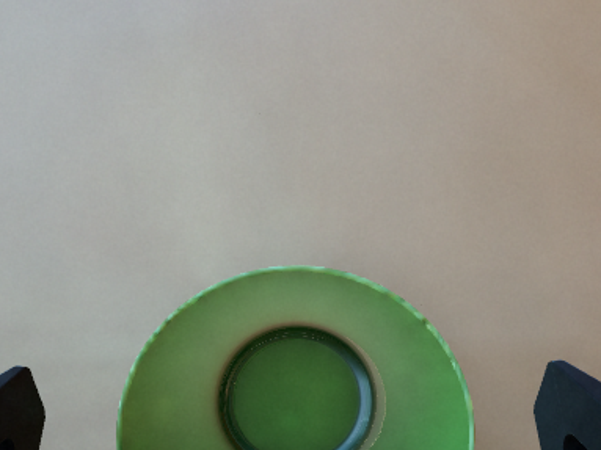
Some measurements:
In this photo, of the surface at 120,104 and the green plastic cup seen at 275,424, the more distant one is the surface at 120,104.
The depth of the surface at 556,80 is 24.2 cm.
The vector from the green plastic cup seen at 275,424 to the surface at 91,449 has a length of 7.6 cm.
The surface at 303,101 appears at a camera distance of 23.8 cm.
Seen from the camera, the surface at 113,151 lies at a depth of 23.3 cm.
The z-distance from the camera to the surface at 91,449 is 21.2 cm.
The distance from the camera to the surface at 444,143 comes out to 23.6 cm.
